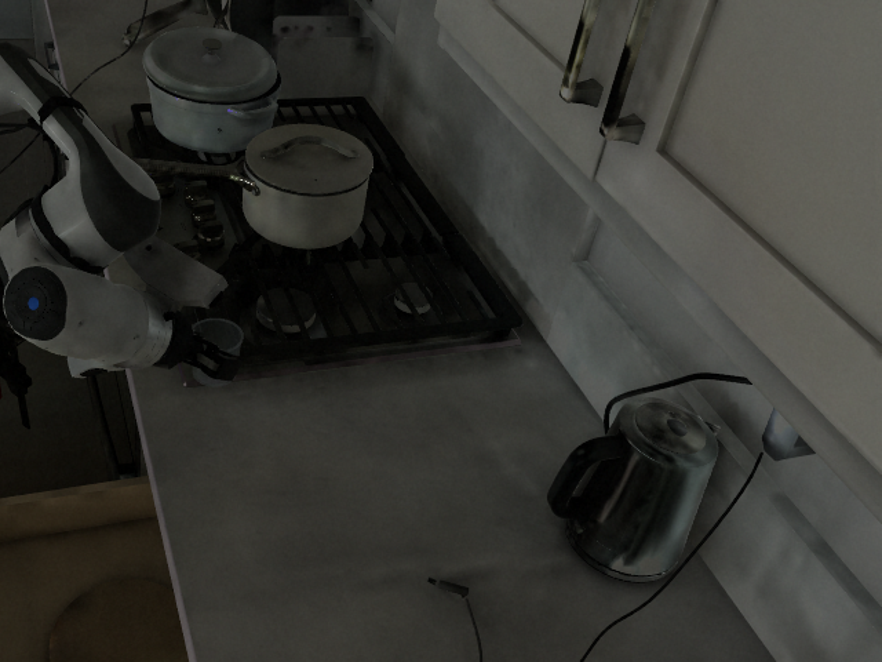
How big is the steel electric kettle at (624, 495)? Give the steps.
Real size ~ 20.8 cm
Edge pixels: (600, 563), (660, 398)
Size in pixels = sqrt((660 - 600)**2 + (563 - 398)**2) = 176 px
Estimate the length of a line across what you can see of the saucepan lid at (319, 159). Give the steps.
Real size ~ 19.9 cm
Edge pixels: (247, 159), (373, 159)
Size in pixels = 373 - 247 = 126 px
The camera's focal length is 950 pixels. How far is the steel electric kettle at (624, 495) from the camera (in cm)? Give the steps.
Depth = focal length * real size / size in pixels = 950 * 20.8 / 176 = 112.3 cm
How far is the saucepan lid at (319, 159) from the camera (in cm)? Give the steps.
Depth = focal length * real size / size in pixels = 950 * 19.9 / 126 = 150.0 cm
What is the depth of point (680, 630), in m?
1.09
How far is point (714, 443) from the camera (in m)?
1.07
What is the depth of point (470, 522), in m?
1.18
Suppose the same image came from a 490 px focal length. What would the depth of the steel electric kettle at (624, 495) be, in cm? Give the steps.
Depth = focal length * real size / size in pixels = 490 * 20.8 / 176 = 57.9 cm
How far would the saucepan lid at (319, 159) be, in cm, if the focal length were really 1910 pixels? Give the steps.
Depth = focal length * real size / size in pixels = 1910 * 19.9 / 126 = 301.7 cm
